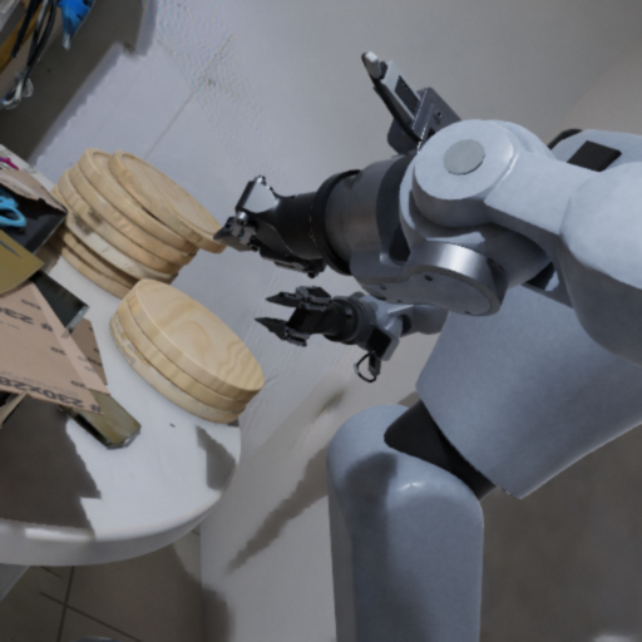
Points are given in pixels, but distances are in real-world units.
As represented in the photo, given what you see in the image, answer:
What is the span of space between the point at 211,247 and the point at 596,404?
22.46 inches

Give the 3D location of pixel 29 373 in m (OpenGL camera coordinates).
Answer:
(-0.191, -0.034, -0.484)

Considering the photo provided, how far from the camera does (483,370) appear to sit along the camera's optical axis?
70.5 cm

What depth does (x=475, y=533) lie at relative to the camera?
74.5cm

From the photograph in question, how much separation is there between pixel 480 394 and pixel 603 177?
1.248 feet

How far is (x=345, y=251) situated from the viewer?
488mm

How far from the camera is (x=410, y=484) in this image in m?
0.716

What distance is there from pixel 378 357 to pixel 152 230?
0.403m

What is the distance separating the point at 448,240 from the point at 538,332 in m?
0.296

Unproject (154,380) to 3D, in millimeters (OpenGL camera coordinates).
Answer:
(-190, -68, -845)

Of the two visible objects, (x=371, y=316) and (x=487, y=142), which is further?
(x=371, y=316)

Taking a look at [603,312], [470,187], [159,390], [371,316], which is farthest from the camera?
[371,316]

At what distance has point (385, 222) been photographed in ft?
1.470

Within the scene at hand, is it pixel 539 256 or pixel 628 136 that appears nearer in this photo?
pixel 539 256

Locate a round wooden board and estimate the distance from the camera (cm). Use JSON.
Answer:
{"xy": [159, 188], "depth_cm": 103.8}

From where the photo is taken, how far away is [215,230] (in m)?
1.084

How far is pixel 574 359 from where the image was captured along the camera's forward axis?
0.643m

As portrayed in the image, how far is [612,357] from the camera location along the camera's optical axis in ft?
2.078
